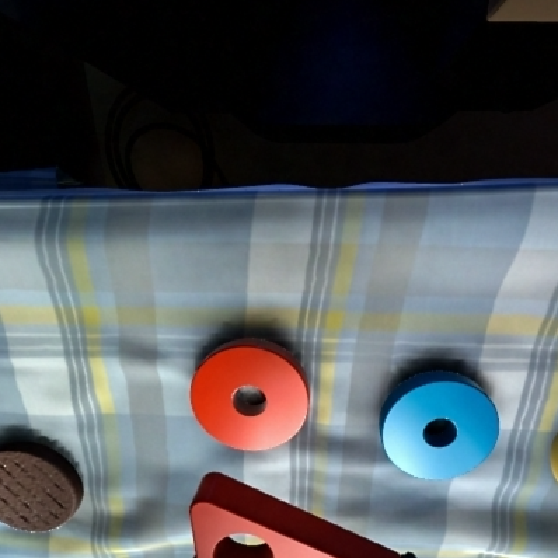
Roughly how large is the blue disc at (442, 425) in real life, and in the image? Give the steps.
True span ≈ 4.5 cm
Opposite edges: (378, 425), (499, 425)
Span in pixels = 499 - 378 = 121 px
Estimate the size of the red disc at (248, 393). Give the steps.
True span ≈ 4.4 cm
Opposite edges: (191, 393), (309, 393)
Span in pixels = 309 - 191 = 118 px
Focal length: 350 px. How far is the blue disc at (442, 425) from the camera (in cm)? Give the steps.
Depth = focal length · true span / span in pixels = 350 · 4.5 / 121 = 13.0 cm
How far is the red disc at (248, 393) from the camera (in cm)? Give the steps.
Depth = focal length · true span / span in pixels = 350 · 4.4 / 118 = 13.1 cm
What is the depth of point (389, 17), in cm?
56.2
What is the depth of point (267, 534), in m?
0.073
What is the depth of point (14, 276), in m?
0.123
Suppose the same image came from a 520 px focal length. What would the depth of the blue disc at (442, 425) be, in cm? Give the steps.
Depth = focal length · true span / span in pixels = 520 · 4.5 / 121 = 19.3 cm
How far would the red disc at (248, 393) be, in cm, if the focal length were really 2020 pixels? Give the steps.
Depth = focal length · true span / span in pixels = 2020 · 4.4 / 118 = 75.3 cm
